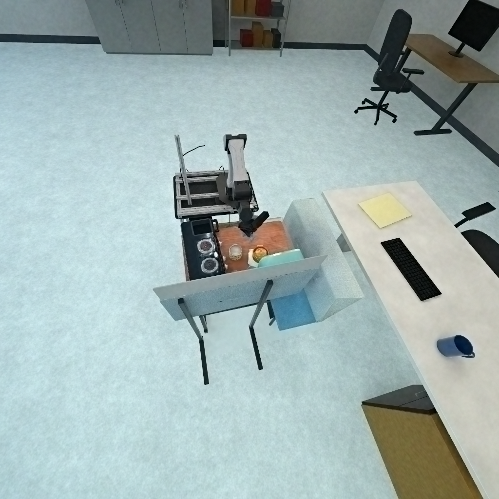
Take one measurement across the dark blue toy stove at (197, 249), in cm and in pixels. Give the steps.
Physical size ≈ 17.9 cm
Opposite edges: (184, 251), (219, 246)
Apparent size = √((219 - 184)² + (251 - 246)²) = 35 px
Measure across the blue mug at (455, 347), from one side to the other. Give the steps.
Physical size ≈ 9.0 cm
Opposite edges: (455, 357), (456, 335)
Apparent size = √((456 - 455)² + (357 - 335)²) = 22 px
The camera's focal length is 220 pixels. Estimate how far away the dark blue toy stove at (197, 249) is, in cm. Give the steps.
Distance from the camera = focal length × physical size / apparent size = 220 × 17.9 / 35 = 112.5 cm
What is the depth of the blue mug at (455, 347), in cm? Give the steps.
Distance from the camera = focal length × physical size / apparent size = 220 × 9.0 / 22 = 90.0 cm
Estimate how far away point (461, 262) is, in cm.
128.0
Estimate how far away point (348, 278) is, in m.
1.071
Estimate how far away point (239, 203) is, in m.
0.949
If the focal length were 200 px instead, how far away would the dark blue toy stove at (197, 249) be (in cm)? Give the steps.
Distance from the camera = focal length × physical size / apparent size = 200 × 17.9 / 35 = 102.3 cm
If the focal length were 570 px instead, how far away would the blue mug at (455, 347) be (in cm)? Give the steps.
Distance from the camera = focal length × physical size / apparent size = 570 × 9.0 / 22 = 233.2 cm
